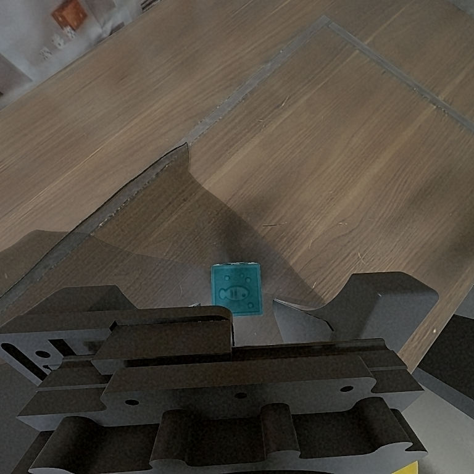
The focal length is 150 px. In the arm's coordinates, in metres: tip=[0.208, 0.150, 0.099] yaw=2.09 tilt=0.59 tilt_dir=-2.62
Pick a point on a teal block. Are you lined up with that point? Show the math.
Teal block: pixel (244, 279)
Spot straight below the gripper: (236, 302)
Error right in the image ~ 0.010 m
Error up in the image ~ 0.023 m
Image right, in the arm's axes = (cos(yaw), sin(yaw)) = (cos(2.09), sin(2.09)) = (-0.496, 0.868)
Image up, in the arm's axes = (-sin(yaw), cos(yaw)) = (-0.868, -0.496)
Move = error right * image right + error up * image up = 0.010 * (-0.496, 0.868) + 0.023 * (-0.868, -0.496) = (-0.025, -0.003) m
New position = tip + move = (0.208, 0.150) + (-0.025, -0.003) = (0.183, 0.147) m
Distance to move = sqrt((-0.025)**2 + (-0.003)**2) = 0.025 m
Lined up (within 0.02 m)? 0.025 >= 0.02, so no
